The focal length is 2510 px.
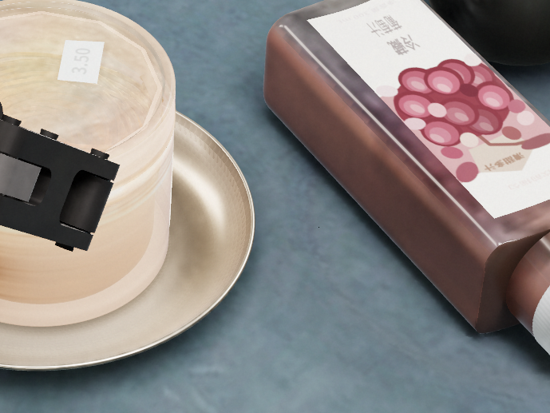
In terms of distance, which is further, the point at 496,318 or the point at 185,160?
the point at 185,160

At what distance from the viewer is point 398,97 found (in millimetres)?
826

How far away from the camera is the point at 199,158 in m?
0.85

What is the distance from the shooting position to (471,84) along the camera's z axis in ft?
2.73

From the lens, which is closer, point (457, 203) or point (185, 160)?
point (457, 203)

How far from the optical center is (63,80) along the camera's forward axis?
30.69 inches

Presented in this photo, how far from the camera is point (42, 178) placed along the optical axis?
623mm

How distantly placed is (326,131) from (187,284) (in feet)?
0.24

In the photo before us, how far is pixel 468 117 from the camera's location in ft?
2.69

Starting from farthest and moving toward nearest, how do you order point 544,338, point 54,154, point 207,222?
point 207,222 > point 544,338 > point 54,154

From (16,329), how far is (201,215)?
80mm

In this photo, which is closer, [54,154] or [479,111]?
[54,154]

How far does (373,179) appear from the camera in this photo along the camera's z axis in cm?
82.4

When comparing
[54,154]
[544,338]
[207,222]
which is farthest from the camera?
[207,222]

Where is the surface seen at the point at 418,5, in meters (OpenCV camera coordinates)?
(0.049, -0.069, 0.863)

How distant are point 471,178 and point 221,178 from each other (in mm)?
91

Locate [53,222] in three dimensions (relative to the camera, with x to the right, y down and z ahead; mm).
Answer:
(-56, 4, 630)

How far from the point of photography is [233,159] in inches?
33.09

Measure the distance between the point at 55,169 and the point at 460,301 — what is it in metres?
0.21

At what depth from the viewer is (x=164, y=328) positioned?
794 mm

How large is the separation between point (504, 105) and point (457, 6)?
0.07m

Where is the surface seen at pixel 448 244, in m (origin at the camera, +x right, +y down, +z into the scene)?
(0.055, 0.012, 0.795)
